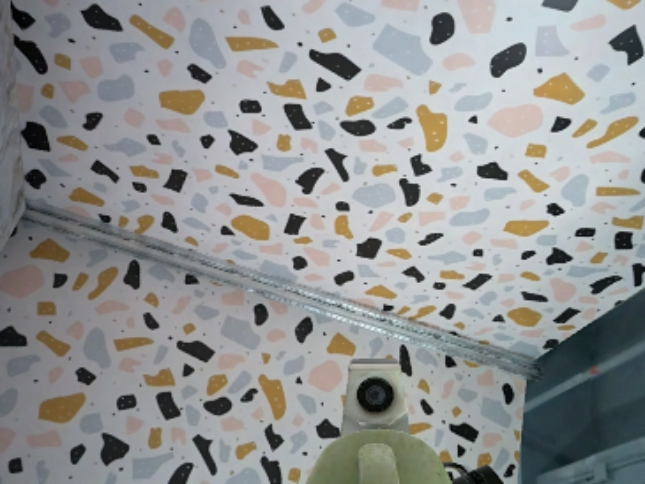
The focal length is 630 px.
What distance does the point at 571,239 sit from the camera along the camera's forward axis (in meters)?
0.90

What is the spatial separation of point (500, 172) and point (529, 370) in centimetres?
51.5

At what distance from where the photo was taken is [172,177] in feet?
3.04

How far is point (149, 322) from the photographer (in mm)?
1018

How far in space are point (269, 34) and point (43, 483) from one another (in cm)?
65.6

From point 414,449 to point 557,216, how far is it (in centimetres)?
67.4

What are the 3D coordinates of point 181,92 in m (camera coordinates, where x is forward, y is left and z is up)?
(0.791, 0.173, 0.184)

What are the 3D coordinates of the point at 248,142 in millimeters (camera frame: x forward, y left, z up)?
(841, 97, 132)

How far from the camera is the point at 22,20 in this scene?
742 millimetres

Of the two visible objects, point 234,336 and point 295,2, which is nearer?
point 295,2

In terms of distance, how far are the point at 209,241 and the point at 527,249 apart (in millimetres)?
507

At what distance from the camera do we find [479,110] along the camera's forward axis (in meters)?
0.73

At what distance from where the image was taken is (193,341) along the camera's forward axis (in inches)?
40.47

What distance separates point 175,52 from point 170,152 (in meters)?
0.18

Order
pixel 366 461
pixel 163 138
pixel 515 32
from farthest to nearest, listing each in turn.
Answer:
1. pixel 163 138
2. pixel 515 32
3. pixel 366 461

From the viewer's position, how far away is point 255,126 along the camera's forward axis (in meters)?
0.82

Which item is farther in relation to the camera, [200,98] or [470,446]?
[470,446]

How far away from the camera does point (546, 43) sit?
64.7cm

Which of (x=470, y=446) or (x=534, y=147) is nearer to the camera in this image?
(x=534, y=147)

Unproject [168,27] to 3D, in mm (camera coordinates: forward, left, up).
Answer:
(716, 170, 238)

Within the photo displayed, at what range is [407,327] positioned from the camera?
1.14 metres

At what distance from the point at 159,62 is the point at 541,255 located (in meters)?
0.60

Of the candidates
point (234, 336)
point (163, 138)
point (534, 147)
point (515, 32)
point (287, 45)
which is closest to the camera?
point (515, 32)
